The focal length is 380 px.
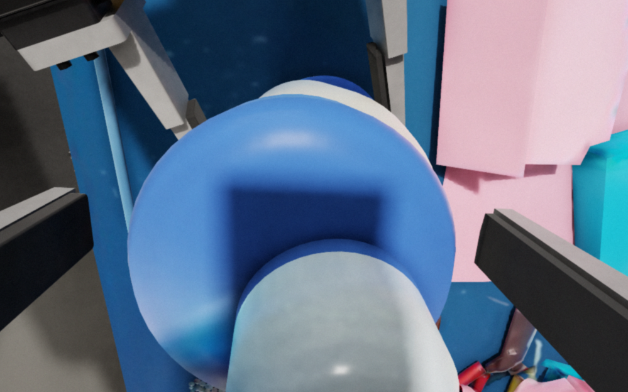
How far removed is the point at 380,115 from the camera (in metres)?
0.09

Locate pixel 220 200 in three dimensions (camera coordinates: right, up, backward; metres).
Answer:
(-0.015, -0.001, -0.060)

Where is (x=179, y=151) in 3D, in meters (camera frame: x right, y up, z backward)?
(-0.021, 0.007, -0.060)

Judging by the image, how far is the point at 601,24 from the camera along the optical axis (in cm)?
21.1

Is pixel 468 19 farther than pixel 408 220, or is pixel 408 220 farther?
pixel 468 19

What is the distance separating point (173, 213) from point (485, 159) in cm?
21.4

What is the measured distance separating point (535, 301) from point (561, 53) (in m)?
0.20

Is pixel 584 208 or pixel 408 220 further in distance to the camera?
pixel 584 208

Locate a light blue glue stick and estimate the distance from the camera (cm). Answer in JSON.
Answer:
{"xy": [127, 201], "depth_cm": 26.0}

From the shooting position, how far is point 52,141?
1.954ft

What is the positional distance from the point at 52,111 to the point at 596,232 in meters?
0.70

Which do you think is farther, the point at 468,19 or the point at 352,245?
the point at 468,19

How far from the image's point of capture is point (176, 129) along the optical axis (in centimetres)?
13.3

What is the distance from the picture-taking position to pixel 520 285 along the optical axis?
69mm

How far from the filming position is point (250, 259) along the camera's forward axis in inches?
2.49

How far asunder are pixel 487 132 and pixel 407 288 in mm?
199

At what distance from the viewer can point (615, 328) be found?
4.9 centimetres

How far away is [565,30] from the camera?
203mm
